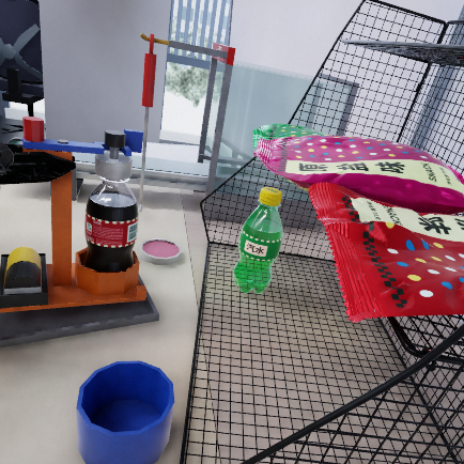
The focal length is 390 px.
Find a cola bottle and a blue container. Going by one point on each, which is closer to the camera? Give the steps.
Cola bottle: at (109, 227), depth ≈ 43.1 cm
Blue container: at (128, 441), depth ≈ 29.2 cm
Depths: 29.2 < 43.1
Answer: blue container
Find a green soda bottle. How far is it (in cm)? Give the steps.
Pixel: (262, 250)
Edge pixels: (238, 242), (278, 252)
Apparent span = √((278 − 238)² + (252 − 242)²) = 41 px
Real span ≈ 5.9 cm
Depth = focal length × real span / apparent span = 390 × 5.9 / 41 = 56.1 cm
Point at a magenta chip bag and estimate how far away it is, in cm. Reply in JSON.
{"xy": [392, 181], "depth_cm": 30.8}
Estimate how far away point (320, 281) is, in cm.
64.5
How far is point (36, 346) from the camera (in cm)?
41.3
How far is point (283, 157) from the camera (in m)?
0.351
